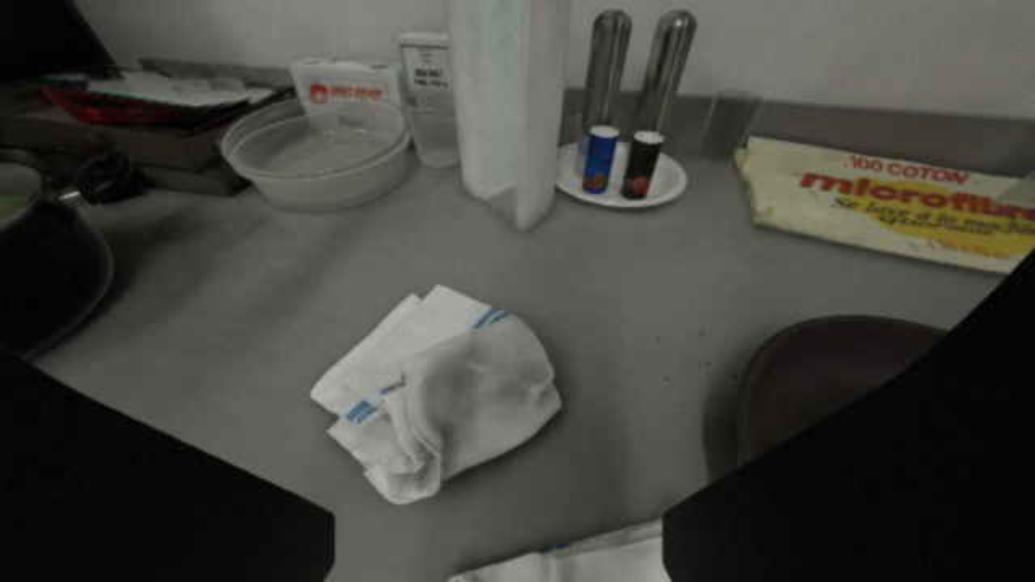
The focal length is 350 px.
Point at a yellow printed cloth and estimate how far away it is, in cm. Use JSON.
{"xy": [859, 199], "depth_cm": 54.2}
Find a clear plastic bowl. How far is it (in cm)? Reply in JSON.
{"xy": [295, 139], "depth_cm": 61.2}
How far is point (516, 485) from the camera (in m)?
0.262
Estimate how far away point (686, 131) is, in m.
0.631
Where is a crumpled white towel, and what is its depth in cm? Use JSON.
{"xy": [418, 374], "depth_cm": 22.0}
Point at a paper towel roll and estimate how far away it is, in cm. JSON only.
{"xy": [526, 88], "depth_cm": 35.8}
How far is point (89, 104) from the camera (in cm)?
51.9
